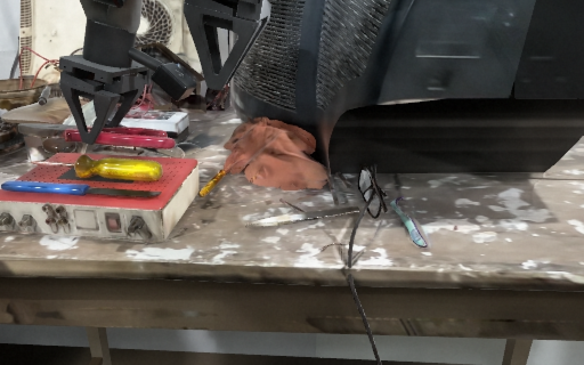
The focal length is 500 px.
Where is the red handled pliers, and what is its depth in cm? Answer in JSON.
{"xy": [104, 138], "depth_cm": 61.1}
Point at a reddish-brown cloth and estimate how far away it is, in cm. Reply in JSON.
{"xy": [273, 152], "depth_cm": 72.6}
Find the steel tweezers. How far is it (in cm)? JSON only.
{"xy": [286, 218], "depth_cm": 59.9}
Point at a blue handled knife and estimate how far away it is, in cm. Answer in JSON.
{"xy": [31, 186], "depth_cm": 56.2}
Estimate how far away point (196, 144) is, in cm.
87.1
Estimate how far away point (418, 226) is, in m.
0.603
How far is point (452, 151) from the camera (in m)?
0.711
